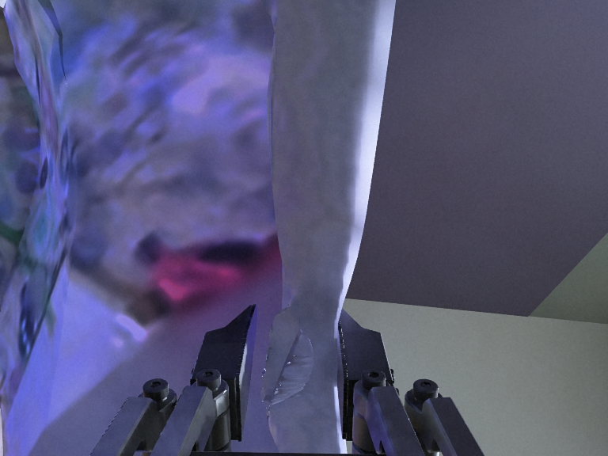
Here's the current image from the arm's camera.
> The surface at (129,424) closer than the surface at (277,317)?
yes
> The surface at (278,444) closer than the surface at (157,125)?
yes
> The surface at (391,427) closer than the surface at (232,370)?
yes
> How far from the camera would you say the surface at (79,362) is? Spell it out.
two hundred eighty-four millimetres
> Now find how far the surface at (157,125) is from the surface at (277,317). Spell it out.
one hundred thirty-one millimetres
> Could you work out the distance between the surface at (391,427) and the surface at (232,370)? Spell it out.
fifty-three millimetres
> Distance, the surface at (278,444) to the surface at (129,424)? Spell it out.
ninety-seven millimetres
